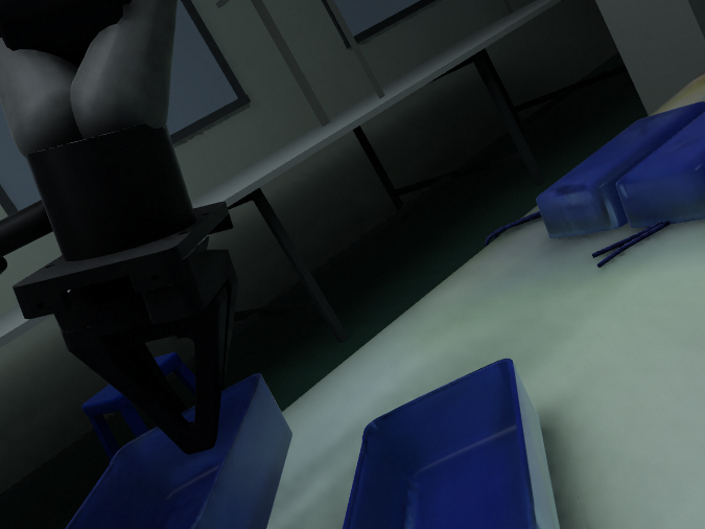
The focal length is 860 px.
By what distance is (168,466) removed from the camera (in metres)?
0.395

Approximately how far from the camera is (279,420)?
14.74 inches

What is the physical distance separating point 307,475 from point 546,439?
6.26 inches

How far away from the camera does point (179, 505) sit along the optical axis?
0.385m

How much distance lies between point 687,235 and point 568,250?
10.5 cm

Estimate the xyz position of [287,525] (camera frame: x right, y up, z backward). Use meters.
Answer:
(-0.033, -0.132, -0.435)

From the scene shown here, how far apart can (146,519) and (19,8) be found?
0.216 meters

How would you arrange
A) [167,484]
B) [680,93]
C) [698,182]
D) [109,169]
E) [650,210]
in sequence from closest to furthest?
[109,169], [167,484], [698,182], [650,210], [680,93]

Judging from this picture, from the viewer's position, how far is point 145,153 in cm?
34.8

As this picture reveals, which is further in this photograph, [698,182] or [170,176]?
[698,182]

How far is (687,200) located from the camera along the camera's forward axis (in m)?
0.511

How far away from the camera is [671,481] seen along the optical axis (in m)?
0.298

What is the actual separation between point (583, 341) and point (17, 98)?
29.0 cm

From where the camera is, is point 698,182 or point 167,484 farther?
point 698,182

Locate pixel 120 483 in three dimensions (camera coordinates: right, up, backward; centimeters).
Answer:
(-10.0, -9.5, -37.6)

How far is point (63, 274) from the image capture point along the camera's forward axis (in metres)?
0.329

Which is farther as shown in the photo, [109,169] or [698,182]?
[698,182]

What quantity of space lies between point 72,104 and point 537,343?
0.270m

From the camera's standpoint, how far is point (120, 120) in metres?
0.344

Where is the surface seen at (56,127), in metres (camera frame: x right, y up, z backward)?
(-0.115, 0.053, -0.345)

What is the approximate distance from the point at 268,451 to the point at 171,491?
75 mm

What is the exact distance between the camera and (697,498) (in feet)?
0.926

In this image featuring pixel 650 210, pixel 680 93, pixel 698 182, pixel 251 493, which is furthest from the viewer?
pixel 680 93
